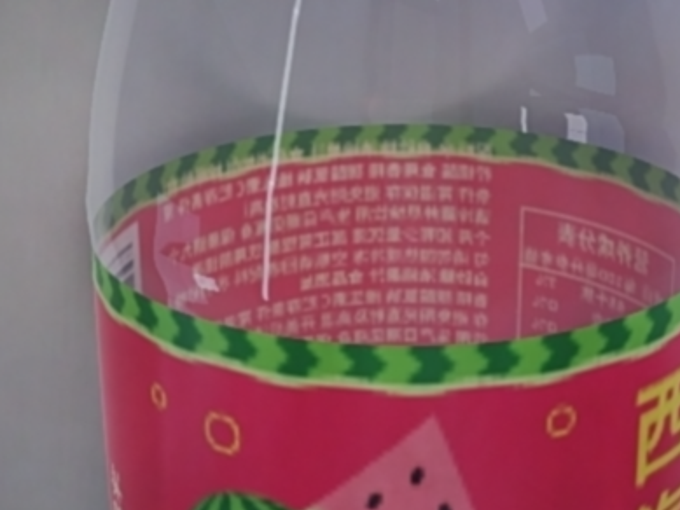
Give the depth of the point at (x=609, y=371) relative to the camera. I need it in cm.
10.8

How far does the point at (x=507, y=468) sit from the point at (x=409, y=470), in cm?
0.8

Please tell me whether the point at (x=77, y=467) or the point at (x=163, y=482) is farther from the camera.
point at (x=77, y=467)

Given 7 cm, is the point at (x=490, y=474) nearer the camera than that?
no

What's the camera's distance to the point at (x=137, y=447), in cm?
12.1

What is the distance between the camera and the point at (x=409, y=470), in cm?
10.7

